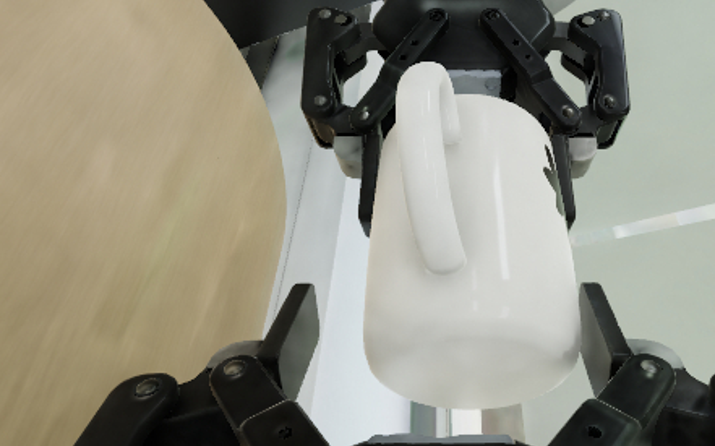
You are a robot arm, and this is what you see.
### checking depth order, the spot at 119,334 or the white mug at 500,261 nearer the camera?
The white mug at 500,261

### What's the distance from my viewpoint to the spot at 407,96 in m?
0.132 metres

### Say the depth of the spot at 266,265. Report lengths in m.
0.586 metres

